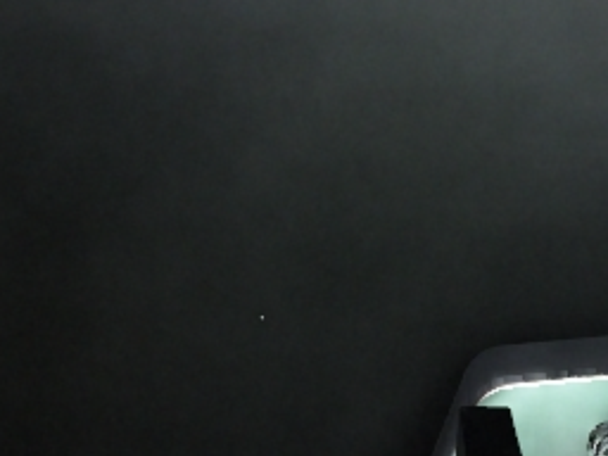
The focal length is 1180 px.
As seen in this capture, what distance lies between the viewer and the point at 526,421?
0.611 ft

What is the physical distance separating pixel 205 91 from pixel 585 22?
0.064 meters

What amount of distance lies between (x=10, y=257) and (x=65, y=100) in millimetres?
29

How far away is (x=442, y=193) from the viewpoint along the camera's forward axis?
0.658 feet

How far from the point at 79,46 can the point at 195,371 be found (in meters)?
0.059

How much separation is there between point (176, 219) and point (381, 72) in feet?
0.142

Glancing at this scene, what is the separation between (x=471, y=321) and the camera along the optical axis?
0.205 metres

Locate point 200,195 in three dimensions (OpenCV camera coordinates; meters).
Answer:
(-0.017, -0.005, 0.205)

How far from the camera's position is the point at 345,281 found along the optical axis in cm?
20.6

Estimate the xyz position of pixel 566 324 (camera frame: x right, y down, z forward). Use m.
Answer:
(0.046, 0.017, 0.203)

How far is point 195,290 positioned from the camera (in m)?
0.209

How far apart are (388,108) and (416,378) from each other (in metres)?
0.048

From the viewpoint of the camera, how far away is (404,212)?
0.202m

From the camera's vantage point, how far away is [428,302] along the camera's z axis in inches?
8.07

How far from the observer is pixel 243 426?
213mm

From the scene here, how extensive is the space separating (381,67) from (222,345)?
0.185ft

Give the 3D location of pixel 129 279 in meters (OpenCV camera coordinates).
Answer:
(-0.030, 0.009, 0.209)

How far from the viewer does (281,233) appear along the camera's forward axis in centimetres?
20.5
